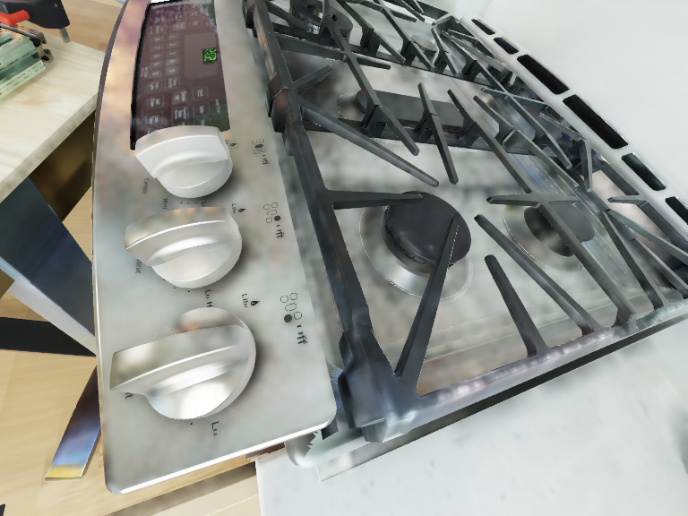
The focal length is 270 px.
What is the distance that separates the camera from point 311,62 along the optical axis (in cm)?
45.5

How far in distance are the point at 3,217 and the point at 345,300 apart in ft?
1.57

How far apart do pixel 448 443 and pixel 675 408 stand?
257 millimetres

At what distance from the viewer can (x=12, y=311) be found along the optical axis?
33.11 inches

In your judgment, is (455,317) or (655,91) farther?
(655,91)

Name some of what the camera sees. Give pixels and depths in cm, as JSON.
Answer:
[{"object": "range knob", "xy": [197, 150], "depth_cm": 18.2}]

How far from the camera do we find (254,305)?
6.15 inches

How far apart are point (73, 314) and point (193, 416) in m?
0.60

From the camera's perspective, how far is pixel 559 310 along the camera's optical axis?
12.65 inches

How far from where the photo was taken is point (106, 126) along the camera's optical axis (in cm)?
23.6

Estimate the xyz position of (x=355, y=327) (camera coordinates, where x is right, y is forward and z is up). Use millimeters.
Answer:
(6, 150, -38)

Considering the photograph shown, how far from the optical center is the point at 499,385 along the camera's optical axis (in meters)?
0.16

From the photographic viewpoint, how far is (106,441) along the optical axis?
5.02 inches

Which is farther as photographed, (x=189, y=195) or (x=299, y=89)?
(x=299, y=89)

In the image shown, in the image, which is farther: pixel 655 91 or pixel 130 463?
pixel 655 91

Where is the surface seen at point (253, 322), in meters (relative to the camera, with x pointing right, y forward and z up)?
(-0.051, 0.152, -0.036)

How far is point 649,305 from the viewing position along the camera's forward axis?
32.8 centimetres

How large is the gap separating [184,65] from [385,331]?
337mm
